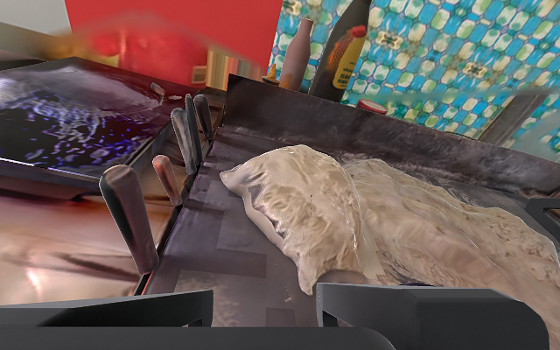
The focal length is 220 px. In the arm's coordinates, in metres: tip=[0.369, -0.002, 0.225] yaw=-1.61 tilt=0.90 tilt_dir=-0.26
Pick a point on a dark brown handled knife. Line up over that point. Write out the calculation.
Dark brown handled knife: pixel (204, 115)
Going straight down, the gripper lands: below the picture
Gap right in the picture ≈ -0.120 m
Gap up in the picture ≈ 0.366 m
Picture right, in the arm's axes = (cos(yaw), sin(yaw)) = (cos(-1.61), sin(-1.61)) = (-0.039, -0.999)
Picture up, in the arm's axes = (-sin(yaw), cos(yaw)) = (0.999, -0.039)
Move = gap right × picture right + gap up × picture up = -0.120 × (-0.039, -0.999) + 0.366 × (0.999, -0.039) = (0.370, 0.106) m
Goal = tip + move = (0.369, -0.002) + (0.370, 0.106) = (0.739, 0.104) m
Length of the move = √(0.370² + 0.106²) = 0.385 m
Lined up before the move (within 0.02 m)? 0.385 ≥ 0.02, so no
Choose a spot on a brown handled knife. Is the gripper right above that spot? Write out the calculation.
Brown handled knife: pixel (119, 178)
Going straight down, the gripper lands: below the picture
Gap right in the picture ≈ -0.127 m
Gap up in the picture ≈ 0.107 m
Picture right, in the arm's axes = (cos(yaw), sin(yaw)) = (cos(-1.61), sin(-1.61)) = (-0.039, -0.999)
Picture up, in the arm's axes = (-sin(yaw), cos(yaw)) = (0.999, -0.039)
Move = gap right × picture right + gap up × picture up = -0.127 × (-0.039, -0.999) + 0.107 × (0.999, -0.039) = (0.112, 0.123) m
Goal = tip + move = (0.369, -0.002) + (0.112, 0.123) = (0.481, 0.121) m
Length of the move = √(0.112² + 0.123²) = 0.166 m
Lined up (within 0.02 m)? 0.166 ≥ 0.02, so no
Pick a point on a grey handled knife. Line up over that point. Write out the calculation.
Grey handled knife: pixel (180, 133)
Going straight down, the gripper lands: below the picture
Gap right in the picture ≈ -0.128 m
Gap up in the picture ≈ 0.261 m
Picture right, in the arm's axes = (cos(yaw), sin(yaw)) = (cos(-1.61), sin(-1.61)) = (-0.039, -0.999)
Picture up, in the arm's axes = (-sin(yaw), cos(yaw)) = (0.999, -0.039)
Move = gap right × picture right + gap up × picture up = -0.128 × (-0.039, -0.999) + 0.261 × (0.999, -0.039) = (0.266, 0.118) m
Goal = tip + move = (0.369, -0.002) + (0.266, 0.118) = (0.635, 0.116) m
Length of the move = √(0.266² + 0.118²) = 0.291 m
Lined up before the move (within 0.02 m)? 0.291 ≥ 0.02, so no
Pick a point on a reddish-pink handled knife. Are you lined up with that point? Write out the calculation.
Reddish-pink handled knife: pixel (167, 172)
Going straight down, the gripper lands: below the picture
Gap right in the picture ≈ -0.114 m
Gap up in the picture ≈ 0.175 m
Picture right, in the arm's axes = (cos(yaw), sin(yaw)) = (cos(-1.61), sin(-1.61)) = (-0.039, -0.999)
Picture up, in the arm's axes = (-sin(yaw), cos(yaw)) = (0.999, -0.039)
Move = gap right × picture right + gap up × picture up = -0.114 × (-0.039, -0.999) + 0.175 × (0.999, -0.039) = (0.179, 0.107) m
Goal = tip + move = (0.369, -0.002) + (0.179, 0.107) = (0.548, 0.105) m
Length of the move = √(0.179² + 0.107²) = 0.209 m
Lined up (within 0.02 m)? 0.209 ≥ 0.02, so no
